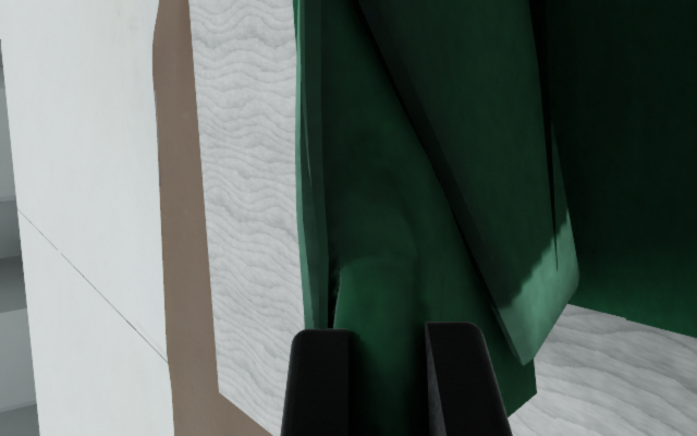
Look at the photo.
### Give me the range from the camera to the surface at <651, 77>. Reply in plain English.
I'd say 174 millimeters.

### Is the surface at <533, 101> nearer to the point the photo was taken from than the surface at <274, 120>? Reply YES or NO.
YES

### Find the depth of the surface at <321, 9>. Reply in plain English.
Estimated at 114 millimeters.

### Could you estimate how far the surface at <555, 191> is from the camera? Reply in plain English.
Its depth is about 159 millimeters.

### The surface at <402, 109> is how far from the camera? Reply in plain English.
It's 126 millimeters away.

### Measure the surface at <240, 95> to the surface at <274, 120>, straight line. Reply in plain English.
Somewhere around 35 millimeters.

